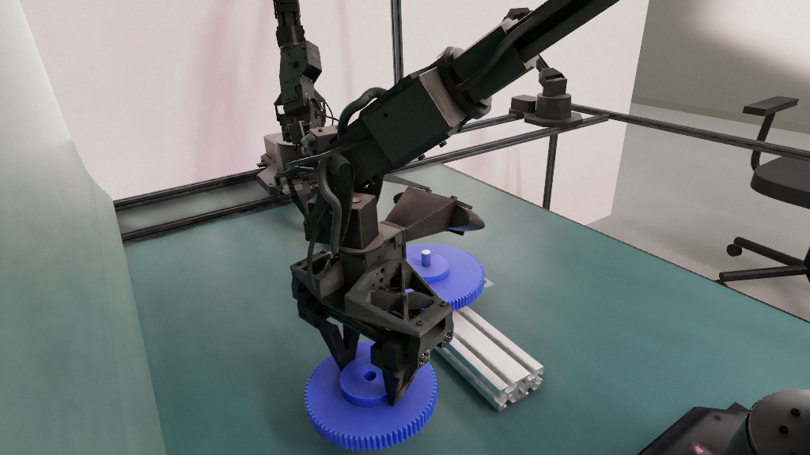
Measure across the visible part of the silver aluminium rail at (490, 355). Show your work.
True size ~ 6.6 cm
Edge pixels: (469, 383), (506, 337)
Apparent size = sqrt((506 - 469)**2 + (383 - 337)**2) = 59 px
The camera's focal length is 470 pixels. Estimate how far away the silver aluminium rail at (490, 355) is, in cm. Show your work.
Distance = focal length * true size / apparent size = 470 * 6.6 / 59 = 52.6 cm
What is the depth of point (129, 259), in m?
0.781
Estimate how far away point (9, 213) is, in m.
0.302
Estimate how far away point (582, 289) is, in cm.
65.6
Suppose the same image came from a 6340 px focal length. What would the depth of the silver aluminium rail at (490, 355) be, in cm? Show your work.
Distance = focal length * true size / apparent size = 6340 * 6.6 / 59 = 709.2 cm
